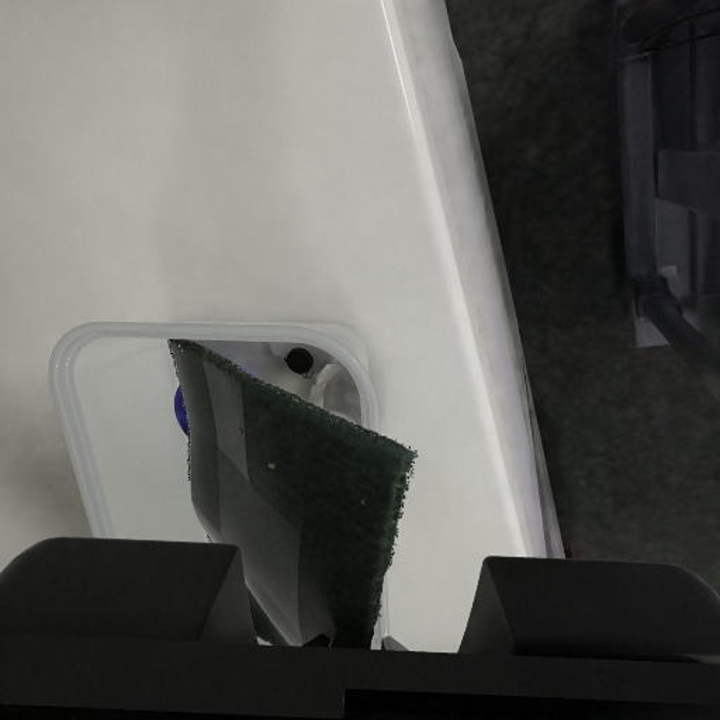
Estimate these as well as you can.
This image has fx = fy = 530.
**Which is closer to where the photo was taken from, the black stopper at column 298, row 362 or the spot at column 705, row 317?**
The black stopper at column 298, row 362

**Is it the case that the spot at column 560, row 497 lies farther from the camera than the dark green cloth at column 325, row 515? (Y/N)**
Y

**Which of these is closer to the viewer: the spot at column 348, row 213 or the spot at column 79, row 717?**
The spot at column 79, row 717

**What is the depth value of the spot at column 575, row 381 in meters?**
1.112 m

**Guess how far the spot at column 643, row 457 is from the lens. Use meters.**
1.139 m

